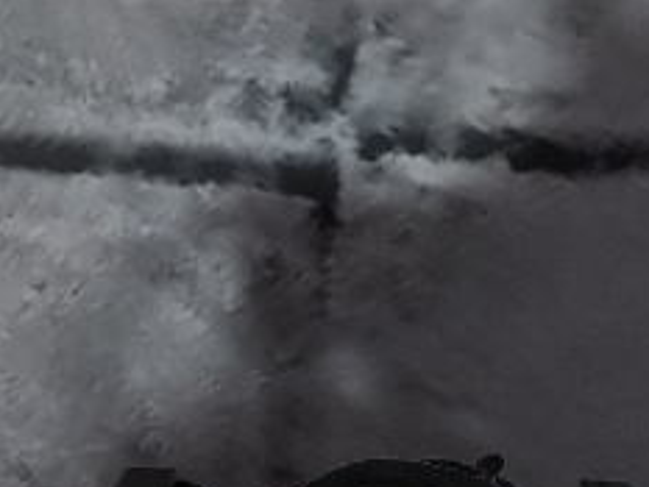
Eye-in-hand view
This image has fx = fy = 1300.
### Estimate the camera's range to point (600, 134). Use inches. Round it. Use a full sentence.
Looking through the camera, point (600, 134) is about 9 inches away.

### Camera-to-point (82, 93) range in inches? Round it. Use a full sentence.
From the lens, point (82, 93) is about 10 inches away.

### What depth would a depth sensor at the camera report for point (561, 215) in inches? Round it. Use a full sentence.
From where the picture was taken, point (561, 215) is about 9 inches away.

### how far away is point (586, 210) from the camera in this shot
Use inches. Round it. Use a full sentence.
Point (586, 210) sits 9 inches from the camera.

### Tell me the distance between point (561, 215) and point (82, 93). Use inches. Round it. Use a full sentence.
The vector from point (561, 215) to point (82, 93) has a length of 4 inches.

